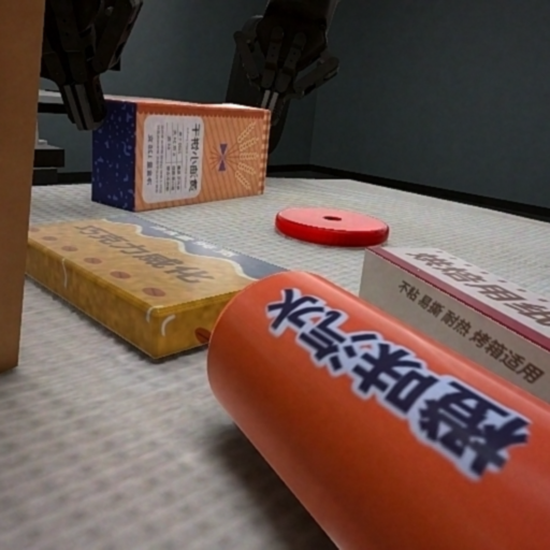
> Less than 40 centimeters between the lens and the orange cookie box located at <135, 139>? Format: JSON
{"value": false}
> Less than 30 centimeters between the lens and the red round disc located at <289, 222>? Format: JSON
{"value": false}
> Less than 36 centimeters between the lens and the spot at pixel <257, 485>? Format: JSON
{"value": true}
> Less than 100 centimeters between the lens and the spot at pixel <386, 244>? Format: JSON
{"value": true}
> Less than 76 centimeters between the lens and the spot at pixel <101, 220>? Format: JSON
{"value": true}
